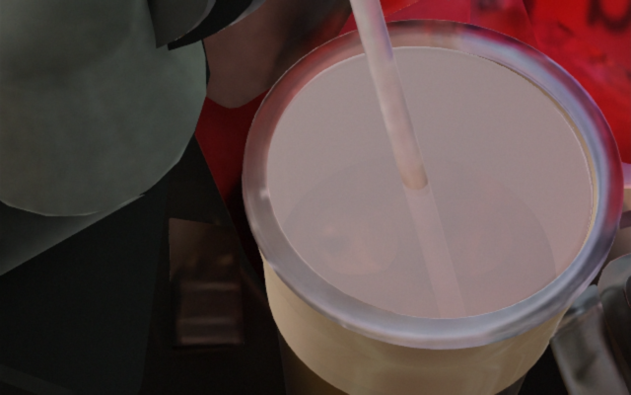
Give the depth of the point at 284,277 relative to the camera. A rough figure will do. 58 centimetres
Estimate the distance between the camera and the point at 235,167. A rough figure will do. 75 centimetres
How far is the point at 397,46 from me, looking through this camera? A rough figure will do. 62 centimetres
